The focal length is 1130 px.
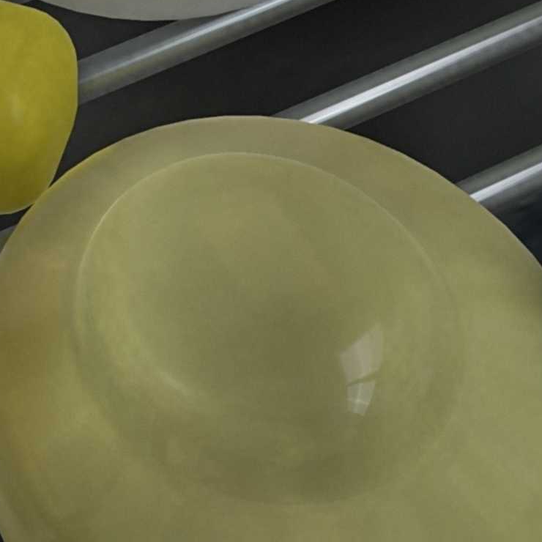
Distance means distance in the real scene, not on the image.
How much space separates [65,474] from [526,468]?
0.036 meters

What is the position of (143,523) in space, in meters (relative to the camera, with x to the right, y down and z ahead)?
(-0.010, 0.019, 0.085)

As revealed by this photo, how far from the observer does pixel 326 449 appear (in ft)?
0.260

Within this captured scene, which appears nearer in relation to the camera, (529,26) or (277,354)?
(277,354)

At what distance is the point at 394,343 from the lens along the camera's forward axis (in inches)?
3.18

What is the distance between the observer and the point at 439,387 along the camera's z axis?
0.083 meters

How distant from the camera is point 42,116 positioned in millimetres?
125

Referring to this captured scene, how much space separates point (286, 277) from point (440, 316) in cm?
1.2

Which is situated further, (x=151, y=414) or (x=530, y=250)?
(x=530, y=250)

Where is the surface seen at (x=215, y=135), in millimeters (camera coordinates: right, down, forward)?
(-5, -12, 101)

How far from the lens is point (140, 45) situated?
0.501 feet

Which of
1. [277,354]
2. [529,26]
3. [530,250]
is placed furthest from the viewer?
[530,250]

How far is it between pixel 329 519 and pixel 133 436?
0.052 feet

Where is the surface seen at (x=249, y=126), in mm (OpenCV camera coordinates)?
(-2, -13, 103)

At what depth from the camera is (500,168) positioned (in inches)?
5.67

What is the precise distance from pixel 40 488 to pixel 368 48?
15.6 centimetres

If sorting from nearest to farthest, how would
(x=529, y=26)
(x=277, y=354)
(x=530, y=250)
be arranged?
1. (x=277, y=354)
2. (x=529, y=26)
3. (x=530, y=250)

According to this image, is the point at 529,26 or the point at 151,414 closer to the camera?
the point at 151,414

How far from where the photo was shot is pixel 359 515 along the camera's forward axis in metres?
0.083

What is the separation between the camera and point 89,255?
86mm

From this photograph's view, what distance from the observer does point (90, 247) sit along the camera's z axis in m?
0.086

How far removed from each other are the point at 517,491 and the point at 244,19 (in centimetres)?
8.9

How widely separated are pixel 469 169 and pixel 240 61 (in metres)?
0.103
